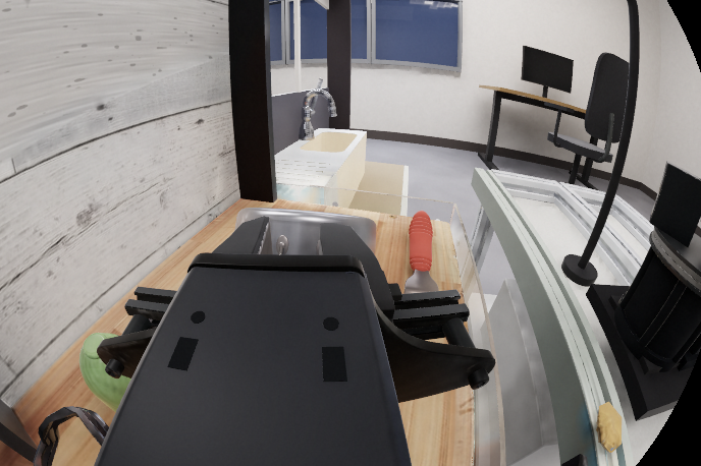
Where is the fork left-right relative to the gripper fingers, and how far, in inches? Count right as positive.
3.5
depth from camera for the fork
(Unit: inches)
8.0
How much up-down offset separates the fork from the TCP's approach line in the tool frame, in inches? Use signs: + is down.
2.4
